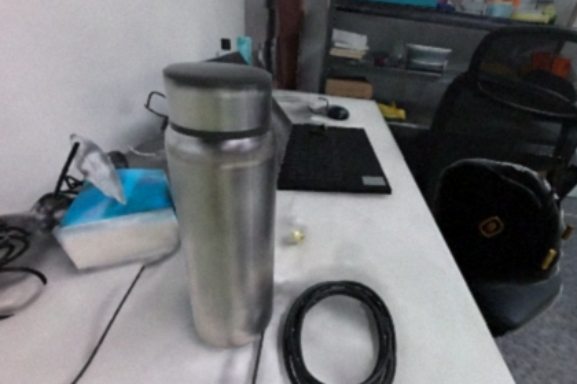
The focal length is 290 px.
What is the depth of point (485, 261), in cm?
68.9
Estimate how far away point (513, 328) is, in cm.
67.5
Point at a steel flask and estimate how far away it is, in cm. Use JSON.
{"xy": [227, 135], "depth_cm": 18.1}
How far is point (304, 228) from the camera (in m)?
0.457
